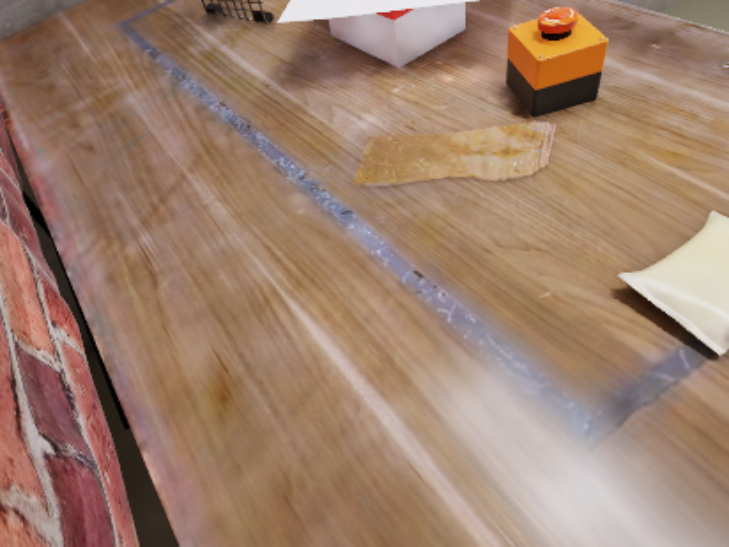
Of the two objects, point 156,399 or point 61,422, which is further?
point 156,399

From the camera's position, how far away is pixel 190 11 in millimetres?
969

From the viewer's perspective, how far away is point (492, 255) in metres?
0.484

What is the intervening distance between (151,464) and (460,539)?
0.233 m

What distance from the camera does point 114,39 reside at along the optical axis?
0.951m

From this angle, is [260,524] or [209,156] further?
[209,156]

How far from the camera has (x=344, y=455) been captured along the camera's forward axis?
38.1cm

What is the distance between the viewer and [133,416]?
427mm

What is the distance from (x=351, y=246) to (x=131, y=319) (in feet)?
0.730

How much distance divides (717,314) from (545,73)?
0.288 meters

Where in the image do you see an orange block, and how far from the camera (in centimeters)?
[545,52], 55.8 centimeters

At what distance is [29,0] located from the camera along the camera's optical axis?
1.067 meters

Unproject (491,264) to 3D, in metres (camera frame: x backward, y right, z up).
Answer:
(-0.477, 0.106, 0.006)

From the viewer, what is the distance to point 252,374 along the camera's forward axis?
43.8cm

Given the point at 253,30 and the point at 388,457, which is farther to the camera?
the point at 253,30

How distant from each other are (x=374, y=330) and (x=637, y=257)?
219 millimetres

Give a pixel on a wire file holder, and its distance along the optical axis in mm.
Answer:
(214,9), 919 mm

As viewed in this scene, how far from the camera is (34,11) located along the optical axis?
42.56 inches

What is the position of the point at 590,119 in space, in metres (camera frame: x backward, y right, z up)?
(-0.584, 0.225, 0.154)

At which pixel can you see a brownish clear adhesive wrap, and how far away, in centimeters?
(517,140), 57.8 centimeters
